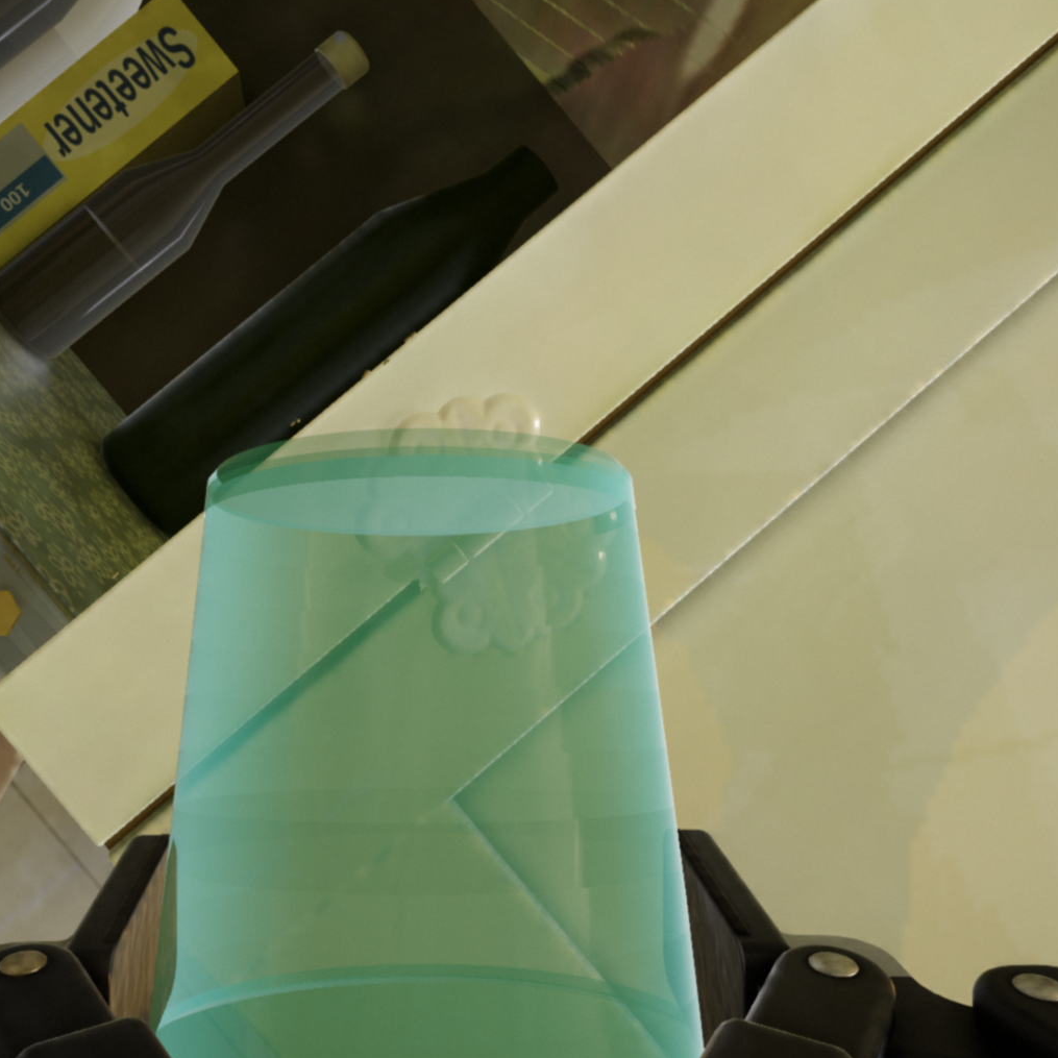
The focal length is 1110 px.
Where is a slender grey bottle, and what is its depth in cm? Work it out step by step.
Pixel: (132, 217)
Edge pixels: (9, 328), (358, 44)
Apparent size = √((358 − 9)² + (328 − 44)²) = 450 px
True size ≈ 19.4 cm
Depth = focal length × true size / apparent size = 1110 × 19.4 / 450 = 47.9 cm
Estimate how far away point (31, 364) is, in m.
0.455
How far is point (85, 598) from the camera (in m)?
0.295
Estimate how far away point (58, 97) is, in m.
0.481
